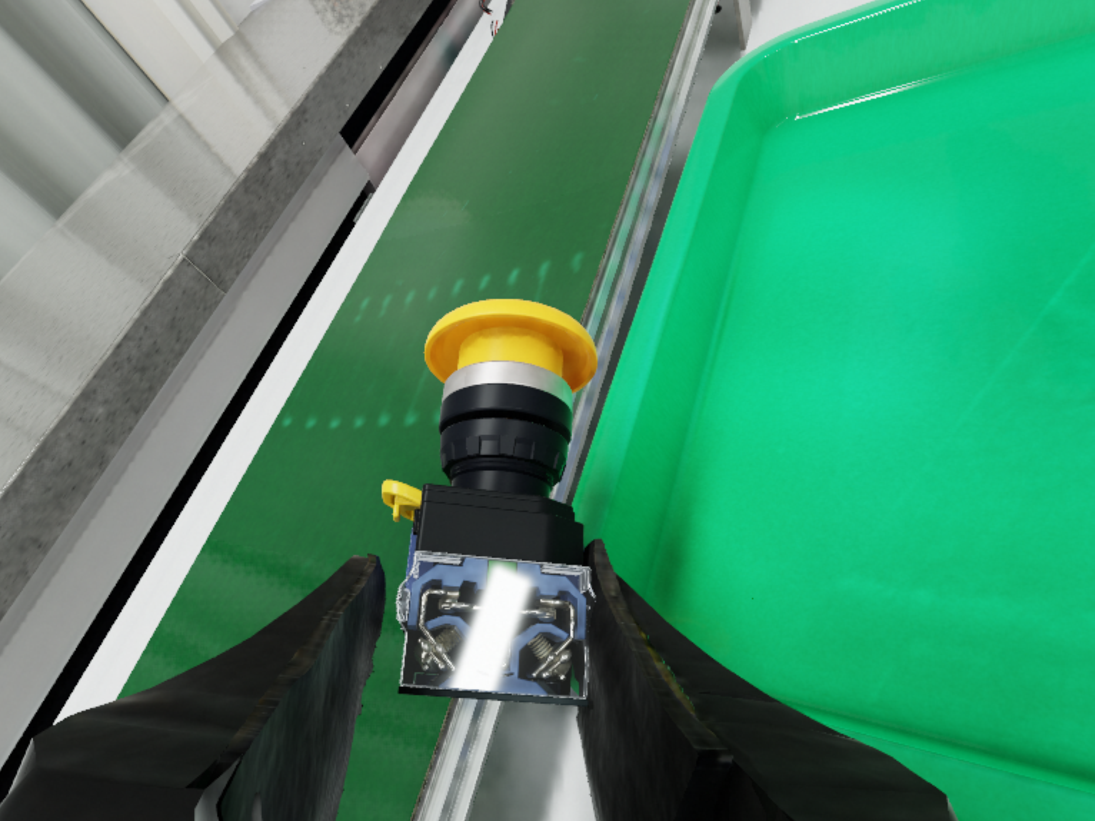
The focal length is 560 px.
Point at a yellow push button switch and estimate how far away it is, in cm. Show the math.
Position in the image: (518, 584)
Endpoints: (487, 699), (490, 299)
Size in the image = √((490 − 487)² + (699 − 299)²) = 400 px
True size ≈ 7.2 cm
Depth = focal length × true size / size in the image = 560 × 7.2 / 400 = 10.1 cm
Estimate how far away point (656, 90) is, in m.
0.248
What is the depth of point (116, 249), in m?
0.494
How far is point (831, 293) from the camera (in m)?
0.212
